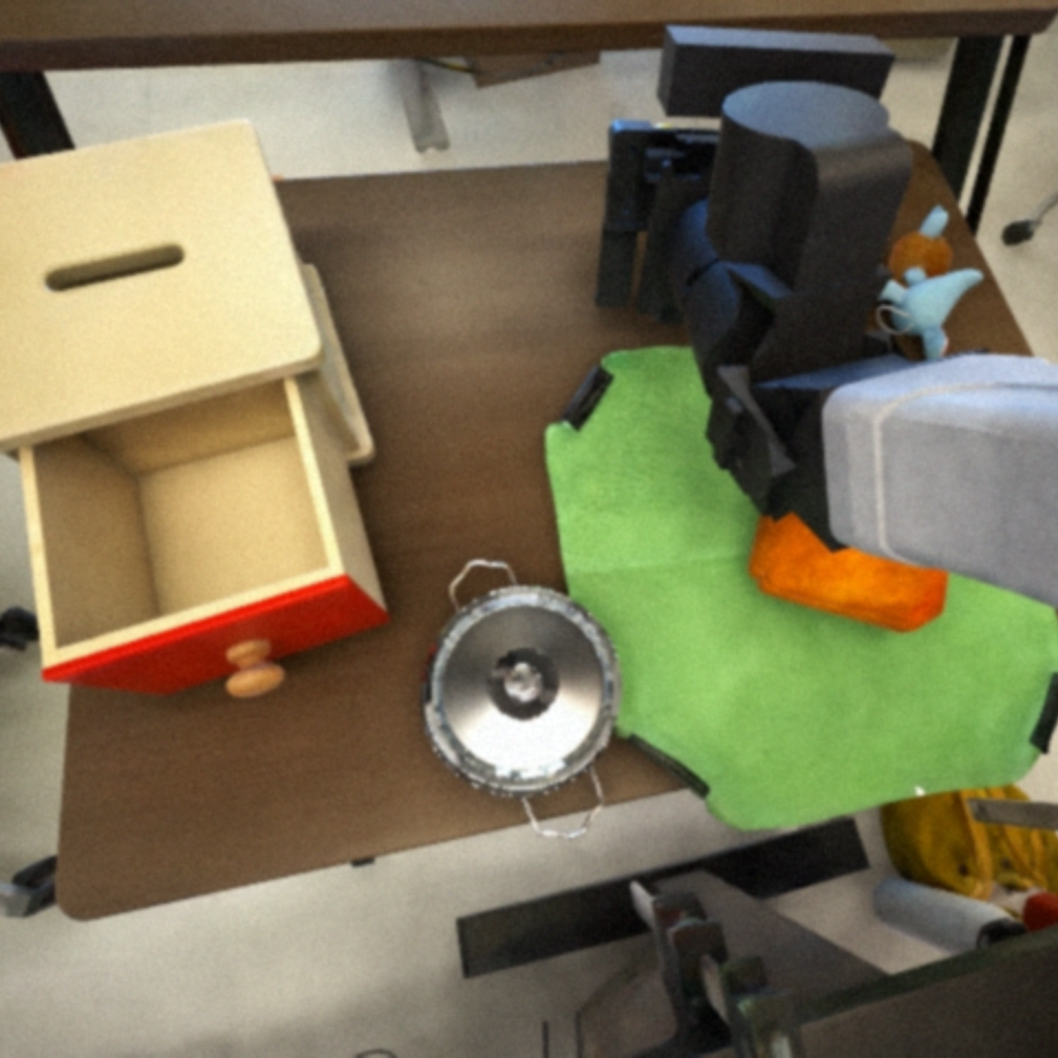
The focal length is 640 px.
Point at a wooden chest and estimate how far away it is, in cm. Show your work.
Location: (186, 560)
Edge pixels: (103, 143), (204, 682)
Size in pixels = √((204 - 103)² + (682 - 143)²) = 548 px
Actual size ≈ 26.3 cm
Depth = focal length × actual size / size in pixels = 640 × 26.3 / 548 = 30.7 cm
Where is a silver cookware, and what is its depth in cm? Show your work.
Location: (486, 693)
Edge pixels: (522, 586), (522, 791)
Size in pixels = 791 - 586 = 205 px
Actual size ≈ 9.8 cm
Depth = focal length × actual size / size in pixels = 640 × 9.8 / 205 = 30.6 cm
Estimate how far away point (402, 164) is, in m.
1.398
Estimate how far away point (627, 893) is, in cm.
90.0
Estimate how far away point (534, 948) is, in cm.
87.5
